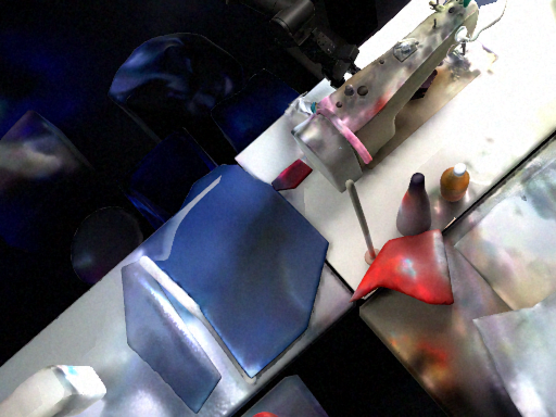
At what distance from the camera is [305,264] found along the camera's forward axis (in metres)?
1.627

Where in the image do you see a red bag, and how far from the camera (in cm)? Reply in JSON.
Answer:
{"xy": [411, 275], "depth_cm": 150.3}

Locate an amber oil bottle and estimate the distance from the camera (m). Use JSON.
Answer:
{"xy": [456, 185], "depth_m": 1.458}

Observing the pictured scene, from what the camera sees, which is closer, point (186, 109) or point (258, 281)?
point (258, 281)

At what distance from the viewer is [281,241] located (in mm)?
1668

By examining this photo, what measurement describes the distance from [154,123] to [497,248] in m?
1.351

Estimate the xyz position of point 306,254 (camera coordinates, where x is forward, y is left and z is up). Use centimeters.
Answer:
(163.4, -8.6, -13.7)

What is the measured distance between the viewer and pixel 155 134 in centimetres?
226.5

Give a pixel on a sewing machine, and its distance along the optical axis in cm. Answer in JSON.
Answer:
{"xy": [397, 78], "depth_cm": 147.5}

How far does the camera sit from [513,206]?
156.6 cm

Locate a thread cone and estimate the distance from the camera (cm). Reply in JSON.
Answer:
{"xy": [420, 213], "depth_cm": 145.7}

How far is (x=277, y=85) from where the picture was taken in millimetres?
1995

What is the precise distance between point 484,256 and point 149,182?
1.298 meters

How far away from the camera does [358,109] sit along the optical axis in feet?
4.837

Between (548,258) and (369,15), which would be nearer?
(548,258)

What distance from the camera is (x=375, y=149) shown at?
1652 millimetres

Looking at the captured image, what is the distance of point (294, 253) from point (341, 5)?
1090 mm

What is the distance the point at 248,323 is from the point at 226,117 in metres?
0.772

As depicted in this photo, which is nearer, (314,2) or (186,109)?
(186,109)

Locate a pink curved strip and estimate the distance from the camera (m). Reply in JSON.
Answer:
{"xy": [340, 127], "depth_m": 1.463}

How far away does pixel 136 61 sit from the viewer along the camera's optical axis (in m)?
2.195

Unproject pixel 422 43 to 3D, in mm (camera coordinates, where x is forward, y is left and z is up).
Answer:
(1481, -391, 444)
